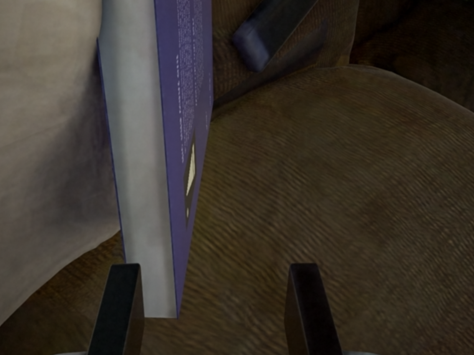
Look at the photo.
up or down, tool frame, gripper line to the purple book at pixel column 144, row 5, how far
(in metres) 0.063 m up
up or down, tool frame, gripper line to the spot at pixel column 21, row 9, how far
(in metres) 0.065 m up
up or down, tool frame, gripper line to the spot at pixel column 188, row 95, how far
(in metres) 0.010 m up
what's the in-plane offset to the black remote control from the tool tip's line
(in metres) 0.058 m to the right, 0.002 m up
